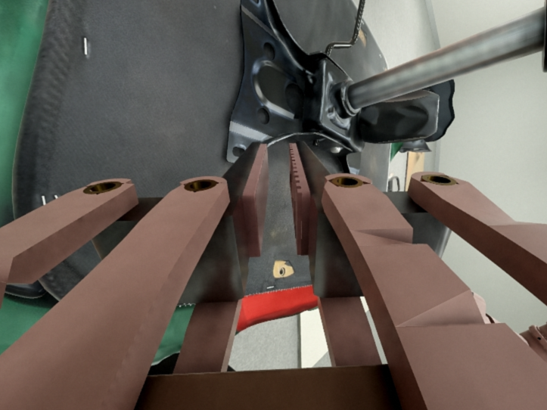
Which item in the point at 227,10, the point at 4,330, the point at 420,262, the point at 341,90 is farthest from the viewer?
the point at 341,90

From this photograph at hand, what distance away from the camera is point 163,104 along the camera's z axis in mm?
179

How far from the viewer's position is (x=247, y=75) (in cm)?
22.0

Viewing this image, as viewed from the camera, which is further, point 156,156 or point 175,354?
point 175,354

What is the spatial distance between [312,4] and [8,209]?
0.37 m

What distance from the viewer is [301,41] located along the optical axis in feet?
0.92

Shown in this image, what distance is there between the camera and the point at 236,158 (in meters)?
0.22

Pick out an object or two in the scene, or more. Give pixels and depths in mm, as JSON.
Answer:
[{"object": "black chair hardware", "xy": [344, 123], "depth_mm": 264}]

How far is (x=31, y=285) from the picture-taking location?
158 millimetres

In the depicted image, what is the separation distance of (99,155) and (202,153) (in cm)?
7.0

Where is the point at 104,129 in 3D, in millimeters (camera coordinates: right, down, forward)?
(-108, -49, 156)

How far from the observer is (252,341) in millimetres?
1383

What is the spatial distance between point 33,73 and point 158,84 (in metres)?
0.06

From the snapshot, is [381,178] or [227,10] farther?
[381,178]

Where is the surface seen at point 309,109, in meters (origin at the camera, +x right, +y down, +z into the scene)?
(0.044, -0.110, 0.255)

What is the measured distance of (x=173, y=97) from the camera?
0.18 metres

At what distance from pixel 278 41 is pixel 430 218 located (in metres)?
0.27

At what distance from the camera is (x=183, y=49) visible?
0.610ft
